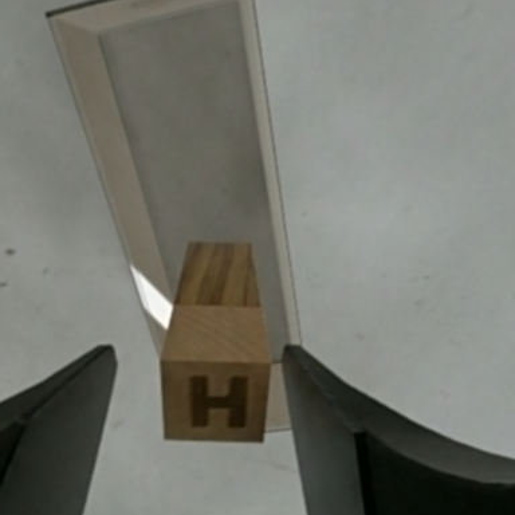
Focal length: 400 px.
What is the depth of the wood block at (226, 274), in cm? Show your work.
Actual size ≈ 2.8 cm
Edges: (181, 273), (256, 275)
Size in pixels = √((256 - 181)² + (275 - 273)²) = 75 px
Depth = focal length · actual size / size in pixels = 400 · 2.8 / 75 = 14.9 cm
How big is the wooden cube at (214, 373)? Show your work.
Actual size ≈ 4.0 cm
Edges: (212, 441), (217, 306)
Size in pixels = √((217 - 212)² + (441 - 306)²) = 135 px
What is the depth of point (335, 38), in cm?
20.2
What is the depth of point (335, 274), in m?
0.26
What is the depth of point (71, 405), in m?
0.10
